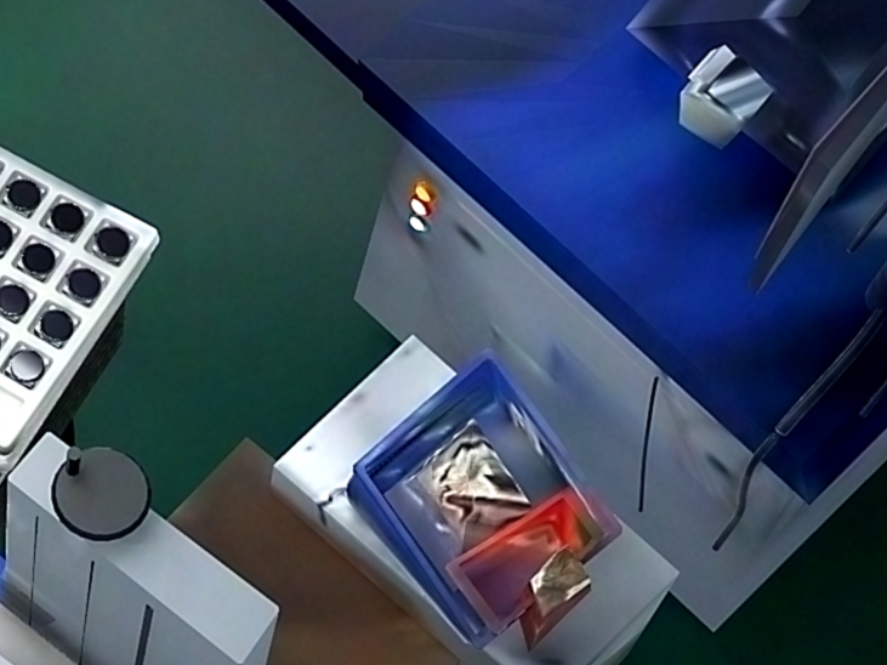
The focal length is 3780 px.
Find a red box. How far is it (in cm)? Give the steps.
Position in the image: (530, 557)
Edge pixels: (478, 615), (599, 526)
Span in pixels = √((599 - 478)² + (615 - 526)²) = 150 px
Real span ≈ 21.1 cm
Depth = focal length × real span / span in pixels = 3780 × 21.1 / 150 = 531.7 cm
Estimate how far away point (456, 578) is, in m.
5.21
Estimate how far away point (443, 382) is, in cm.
540.0
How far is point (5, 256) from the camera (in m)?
5.14
